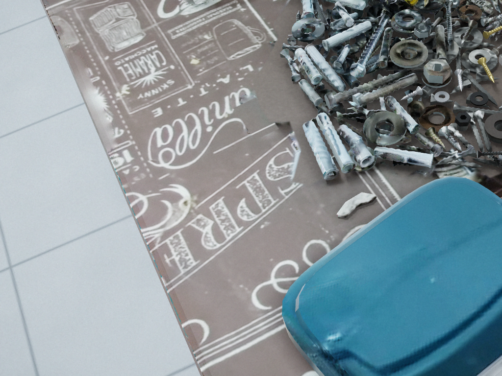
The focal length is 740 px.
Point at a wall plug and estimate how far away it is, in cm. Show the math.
Location: (413, 160)
Edge pixels: (374, 152), (432, 161)
Size in the image = sqrt((432 - 374)^2 + (161 - 152)^2) = 59 px
Actual size: about 3.7 cm
Distance from the camera = focal length * actual size / size in the image = 740 * 3.7 / 59 = 46.4 cm
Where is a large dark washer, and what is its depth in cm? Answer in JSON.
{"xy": [496, 117], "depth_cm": 48.1}
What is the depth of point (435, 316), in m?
0.391
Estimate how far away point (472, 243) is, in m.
0.413
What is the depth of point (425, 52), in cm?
50.6
